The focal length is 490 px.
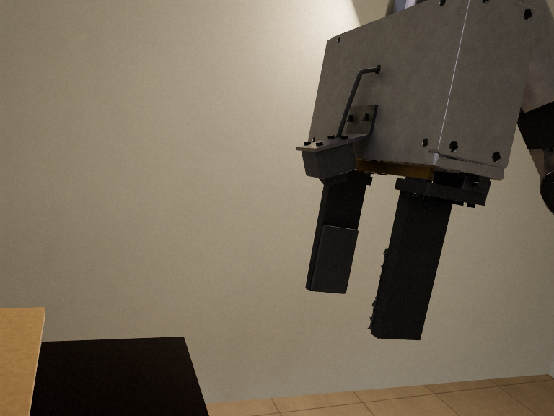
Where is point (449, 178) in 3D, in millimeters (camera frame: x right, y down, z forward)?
(87, -15, 246)

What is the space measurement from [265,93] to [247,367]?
1.194 metres

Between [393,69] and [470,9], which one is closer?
[470,9]

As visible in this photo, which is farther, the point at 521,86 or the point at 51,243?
the point at 51,243

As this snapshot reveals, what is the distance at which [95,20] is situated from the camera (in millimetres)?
1636

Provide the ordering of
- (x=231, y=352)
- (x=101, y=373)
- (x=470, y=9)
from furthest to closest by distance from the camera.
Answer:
1. (x=231, y=352)
2. (x=101, y=373)
3. (x=470, y=9)

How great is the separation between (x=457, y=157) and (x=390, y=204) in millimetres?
2031

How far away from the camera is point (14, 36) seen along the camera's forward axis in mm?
1571

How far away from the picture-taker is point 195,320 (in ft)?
6.674

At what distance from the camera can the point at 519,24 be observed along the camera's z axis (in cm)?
22.9

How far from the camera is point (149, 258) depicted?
1.902 metres

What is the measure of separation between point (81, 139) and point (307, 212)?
3.076 feet

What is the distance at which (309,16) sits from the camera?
73.71 inches

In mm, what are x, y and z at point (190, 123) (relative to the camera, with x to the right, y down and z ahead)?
(-326, -318, 1824)

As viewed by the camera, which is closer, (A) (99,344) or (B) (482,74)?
(B) (482,74)

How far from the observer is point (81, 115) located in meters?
1.694

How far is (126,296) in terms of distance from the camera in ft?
6.266

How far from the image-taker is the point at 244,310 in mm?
2100

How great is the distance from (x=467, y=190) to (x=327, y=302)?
6.710 feet

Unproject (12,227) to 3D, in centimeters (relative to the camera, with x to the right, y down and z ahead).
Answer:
(-93.1, 6.7, 171.0)

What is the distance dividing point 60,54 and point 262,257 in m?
1.072

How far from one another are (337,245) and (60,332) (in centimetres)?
181.3

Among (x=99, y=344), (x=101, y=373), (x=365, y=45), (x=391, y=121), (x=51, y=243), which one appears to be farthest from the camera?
(x=51, y=243)
